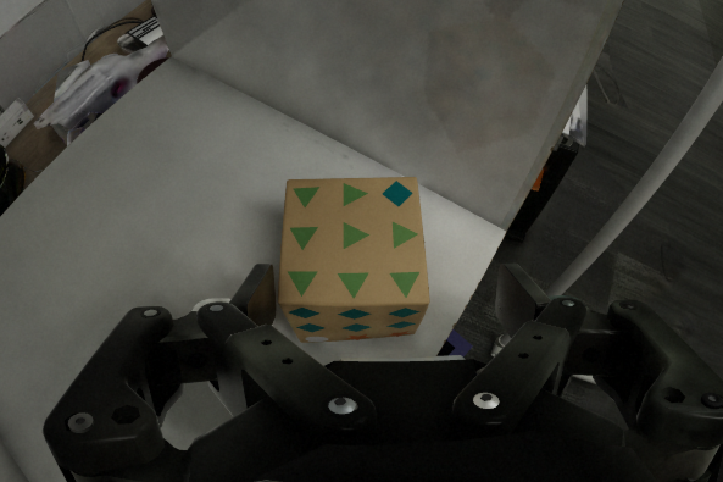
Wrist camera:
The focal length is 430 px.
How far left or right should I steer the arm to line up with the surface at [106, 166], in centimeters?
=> 18.9 cm to the left
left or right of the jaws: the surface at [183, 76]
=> left
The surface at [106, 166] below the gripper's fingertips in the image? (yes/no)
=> no
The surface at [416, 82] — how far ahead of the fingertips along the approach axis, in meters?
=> 0.037 m
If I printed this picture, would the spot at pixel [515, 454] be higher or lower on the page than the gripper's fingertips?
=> lower
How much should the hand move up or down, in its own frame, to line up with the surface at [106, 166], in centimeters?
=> 3.3 cm up
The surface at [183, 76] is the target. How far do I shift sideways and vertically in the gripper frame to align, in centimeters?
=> 15.2 cm to the left, 9.6 cm up
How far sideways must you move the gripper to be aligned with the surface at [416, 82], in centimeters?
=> 1.5 cm to the right
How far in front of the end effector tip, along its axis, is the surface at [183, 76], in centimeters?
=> 16.0 cm
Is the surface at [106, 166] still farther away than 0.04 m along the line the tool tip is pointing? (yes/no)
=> yes
